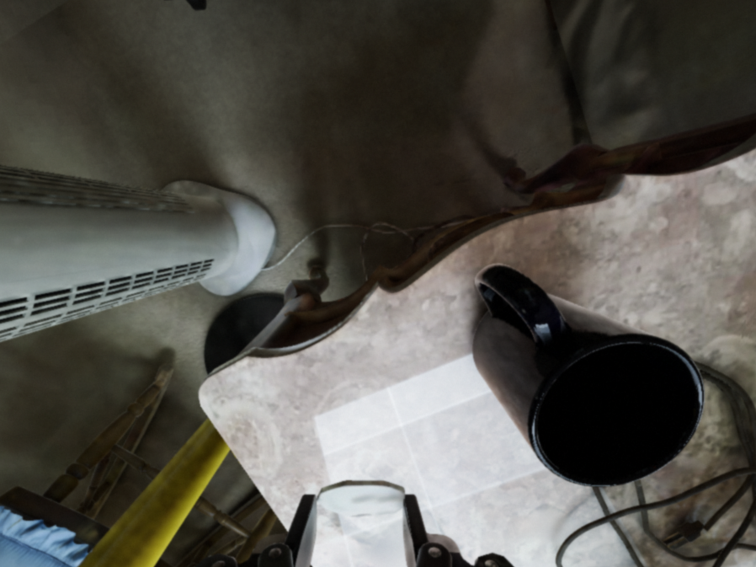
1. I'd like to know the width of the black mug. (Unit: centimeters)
approximately 8 cm
